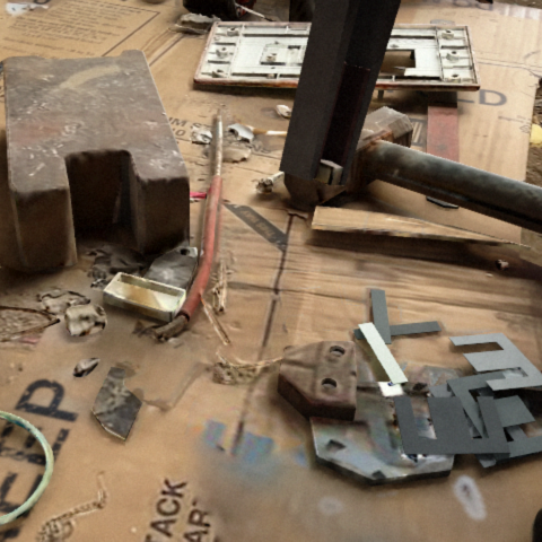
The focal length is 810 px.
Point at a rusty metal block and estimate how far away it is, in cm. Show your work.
Pixel: (108, 145)
Edges: (7, 163), (180, 152)
Apparent span = sqrt((180 - 7)^2 + (163 - 152)^2) = 173 px
True span: about 10.2 cm
Depth = focal length * true span / apparent span = 810 * 10.2 / 173 = 47.8 cm
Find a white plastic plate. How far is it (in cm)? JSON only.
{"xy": [273, 66], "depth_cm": 71.7}
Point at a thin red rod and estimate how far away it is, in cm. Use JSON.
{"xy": [209, 220], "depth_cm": 52.3}
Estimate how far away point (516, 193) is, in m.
0.50
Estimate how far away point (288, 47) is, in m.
0.74
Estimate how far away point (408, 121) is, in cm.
59.2
